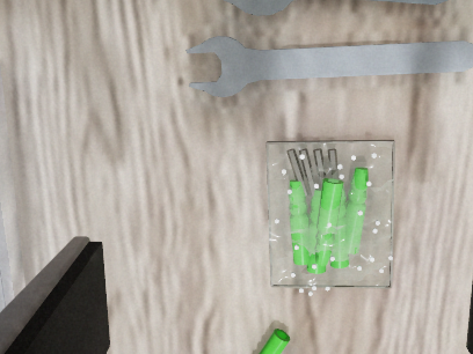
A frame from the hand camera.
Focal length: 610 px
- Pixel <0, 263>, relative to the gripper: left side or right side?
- Left.
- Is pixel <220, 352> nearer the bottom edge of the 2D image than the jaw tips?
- Yes.
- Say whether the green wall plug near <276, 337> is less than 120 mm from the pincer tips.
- Yes.
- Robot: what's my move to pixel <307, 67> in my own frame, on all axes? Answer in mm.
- 8 mm to the right; 49 mm up; 54 mm forward.
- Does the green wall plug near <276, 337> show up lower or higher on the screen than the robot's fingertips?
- Lower.
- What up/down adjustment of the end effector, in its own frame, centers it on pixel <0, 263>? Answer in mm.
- 17 mm down.
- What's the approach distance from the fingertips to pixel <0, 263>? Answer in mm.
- ~57 mm.
